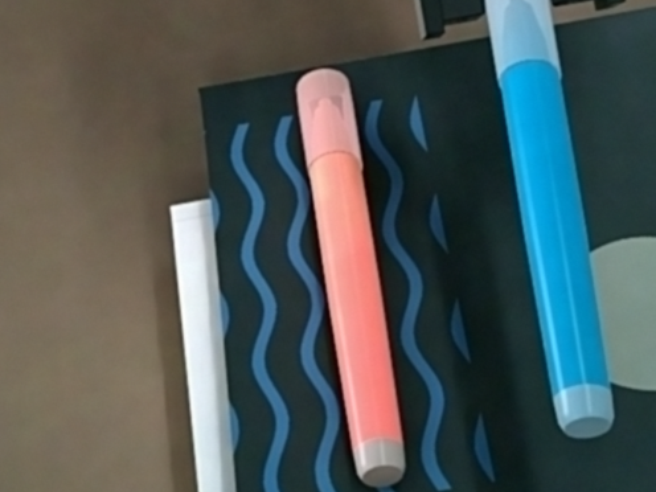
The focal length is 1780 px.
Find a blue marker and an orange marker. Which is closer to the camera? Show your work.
Blue marker: pixel (548, 261), depth ≈ 39.8 cm
Orange marker: pixel (359, 277), depth ≈ 46.7 cm
Comparison: 39.8 < 46.7
Closer to the camera: blue marker
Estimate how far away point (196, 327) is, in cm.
49.9
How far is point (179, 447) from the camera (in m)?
0.511
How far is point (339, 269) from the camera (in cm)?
47.0
